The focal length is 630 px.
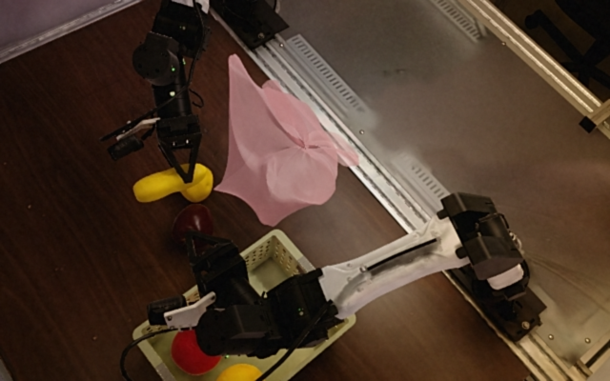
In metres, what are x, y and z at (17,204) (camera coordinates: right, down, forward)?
(-0.522, 0.025, 1.138)

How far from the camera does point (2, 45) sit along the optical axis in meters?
1.327

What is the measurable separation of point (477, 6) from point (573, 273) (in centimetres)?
69.1

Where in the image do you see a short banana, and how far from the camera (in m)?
[160, 186], 0.978 m

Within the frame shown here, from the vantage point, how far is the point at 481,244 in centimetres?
73.1

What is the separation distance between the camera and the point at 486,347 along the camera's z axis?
3.648ft

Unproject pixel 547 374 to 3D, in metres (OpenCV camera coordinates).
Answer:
(0.426, 0.324, 1.099)

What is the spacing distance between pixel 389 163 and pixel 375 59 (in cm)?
26.9

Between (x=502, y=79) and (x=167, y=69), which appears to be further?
(x=502, y=79)

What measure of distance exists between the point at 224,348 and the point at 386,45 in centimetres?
89.2

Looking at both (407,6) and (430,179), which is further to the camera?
(407,6)

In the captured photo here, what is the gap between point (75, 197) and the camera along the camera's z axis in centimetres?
115.7

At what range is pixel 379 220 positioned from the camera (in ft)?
3.958

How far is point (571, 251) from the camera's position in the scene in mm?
1216

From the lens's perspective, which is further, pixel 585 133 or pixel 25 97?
pixel 585 133

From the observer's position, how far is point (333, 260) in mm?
1156

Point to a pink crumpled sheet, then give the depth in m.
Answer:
[258,169], 1.092 m

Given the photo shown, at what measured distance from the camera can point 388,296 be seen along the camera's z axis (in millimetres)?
1135

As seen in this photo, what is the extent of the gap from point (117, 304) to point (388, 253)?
0.536 metres
